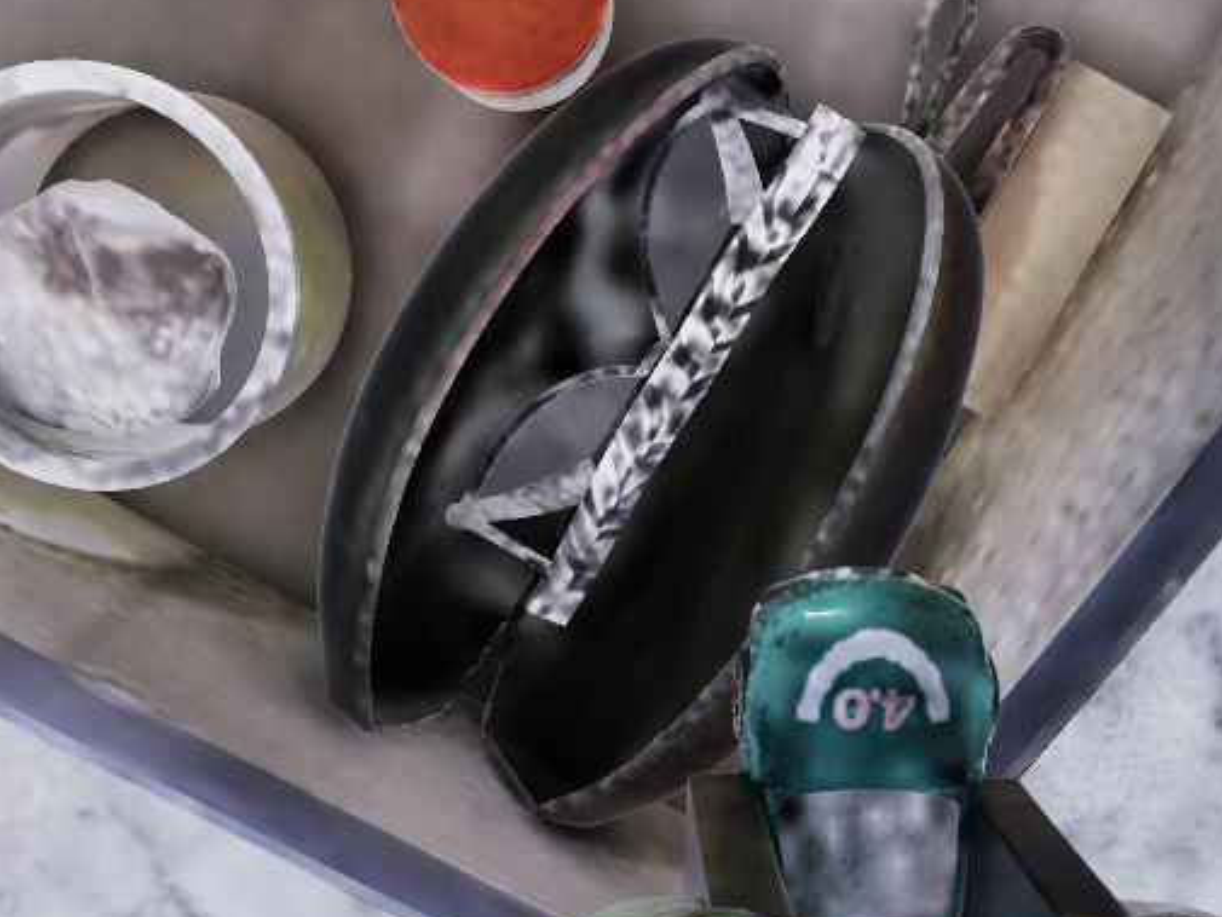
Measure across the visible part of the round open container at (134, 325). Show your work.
True size ≈ 8.2 cm
Edges: (42, 481), (168, 84)
Size in pixels = √((168 - 42)² + (481 - 84)²) = 417 px
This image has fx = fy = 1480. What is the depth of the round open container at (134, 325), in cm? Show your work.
Distance from the camera = focal length × true size / size in pixels = 1480 × 8.2 / 417 = 29.1 cm
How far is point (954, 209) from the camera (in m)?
0.28
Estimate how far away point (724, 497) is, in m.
0.34
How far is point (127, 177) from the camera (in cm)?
34.0
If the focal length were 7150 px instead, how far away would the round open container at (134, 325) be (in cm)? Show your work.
Distance from the camera = focal length × true size / size in pixels = 7150 × 8.2 / 417 = 140.6 cm
